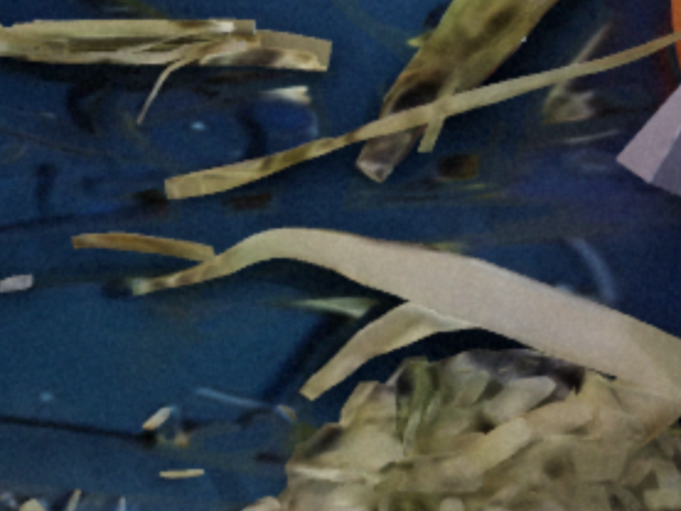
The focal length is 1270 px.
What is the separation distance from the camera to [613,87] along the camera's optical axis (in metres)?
0.51

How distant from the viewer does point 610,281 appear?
1.458ft

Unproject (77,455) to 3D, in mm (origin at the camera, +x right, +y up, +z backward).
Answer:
(-82, -63, -393)

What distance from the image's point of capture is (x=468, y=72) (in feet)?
1.62

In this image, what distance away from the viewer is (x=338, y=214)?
1.525 ft

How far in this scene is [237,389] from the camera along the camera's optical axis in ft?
1.35

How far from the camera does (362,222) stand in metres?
0.46

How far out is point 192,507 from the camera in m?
0.38

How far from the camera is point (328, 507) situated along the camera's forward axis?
0.38 m

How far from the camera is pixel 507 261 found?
0.45 m
